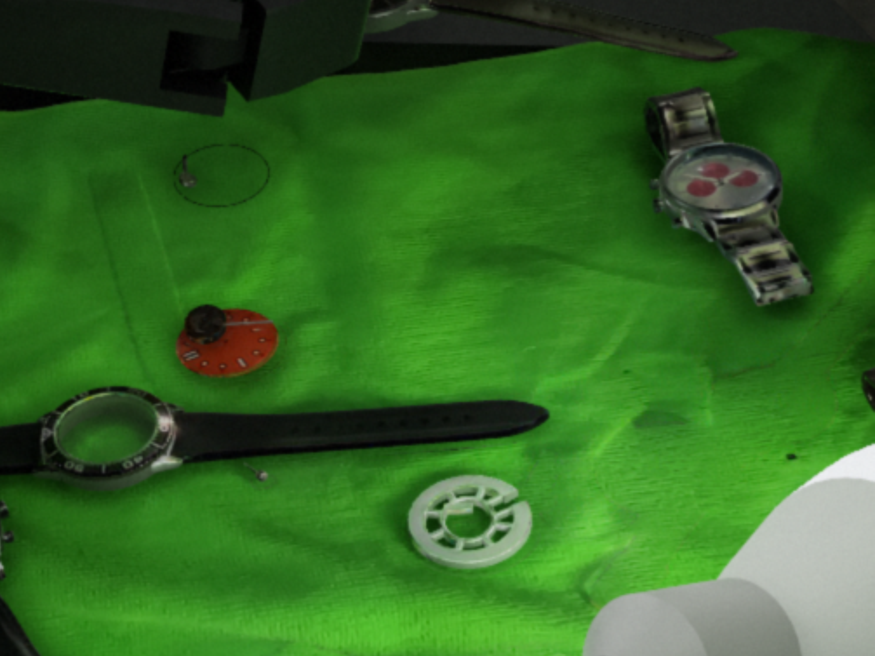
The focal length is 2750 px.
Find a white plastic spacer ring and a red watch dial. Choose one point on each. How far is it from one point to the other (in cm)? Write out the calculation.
White plastic spacer ring: at (423, 500), depth ≈ 84.4 cm
Red watch dial: at (263, 340), depth ≈ 91.0 cm
Difference across the image ≈ 6.9 cm
Depth difference = 91.0 - 84.4 = 6.6 cm
Distance = √(difference across the image² + depth difference²) = √(6.9² + 6.6²) = 9.5 cm
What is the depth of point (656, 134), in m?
0.967
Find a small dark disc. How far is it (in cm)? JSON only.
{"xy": [206, 321], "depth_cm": 91.4}
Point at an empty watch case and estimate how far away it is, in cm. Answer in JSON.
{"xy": [101, 451], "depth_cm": 86.5}
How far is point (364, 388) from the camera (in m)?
0.892
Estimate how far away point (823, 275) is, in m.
0.914
